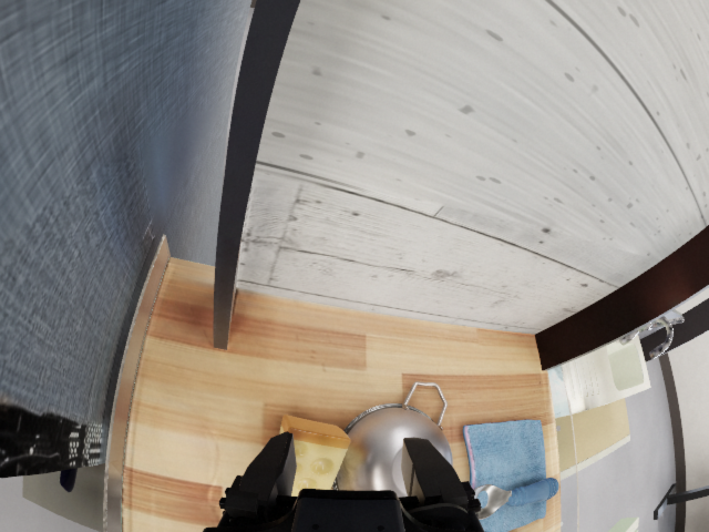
> distance camera the blue towel at (509, 444)
A: 17.0 inches
B: 8.6 inches
B
> What's the range from the camera to the spoon at (534, 490)?
A: 4.4 inches
B: 1.6 inches
C: 2.6 inches
D: 7.4 inches
D
> Tell me the distance between the spoon at (534, 490) and the blue towel at (509, 444).
A: 4.3 inches
B: 2.1 inches
C: 8.7 inches
D: 1.0 inches
B
> Distance of point (492, 457) relative to point (419, 531)?
A: 3.7 inches
B: 7.5 inches
B
> Taking point (392, 481) as the reference, how far behind it is point (490, 503) in depth?
A: 0.6 inches
B: 1.9 inches
C: 3.4 inches
D: 1.1 inches
D
> distance camera point (540, 431)
A: 9.3 inches
B: 15.1 inches
C: 3.5 inches
D: 5.7 inches
A
